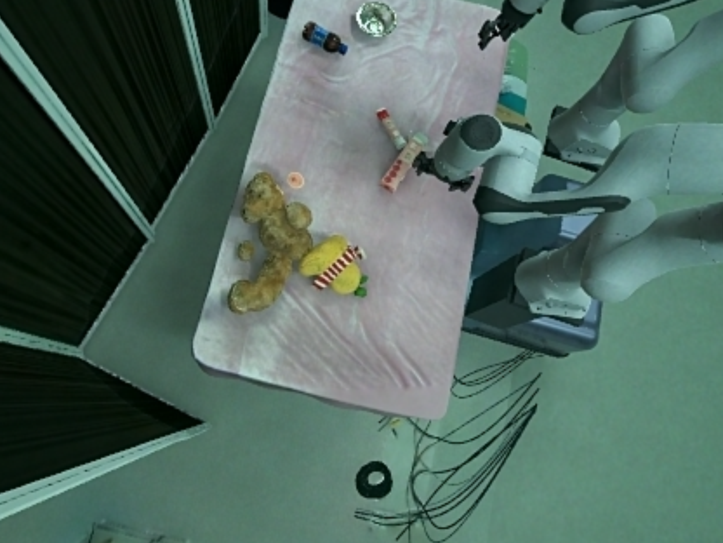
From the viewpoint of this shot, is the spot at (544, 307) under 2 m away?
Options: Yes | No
Yes
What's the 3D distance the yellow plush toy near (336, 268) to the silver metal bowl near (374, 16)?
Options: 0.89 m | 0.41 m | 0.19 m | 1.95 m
0.89 m
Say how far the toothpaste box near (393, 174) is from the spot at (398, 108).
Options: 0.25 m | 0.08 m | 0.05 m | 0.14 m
0.25 m
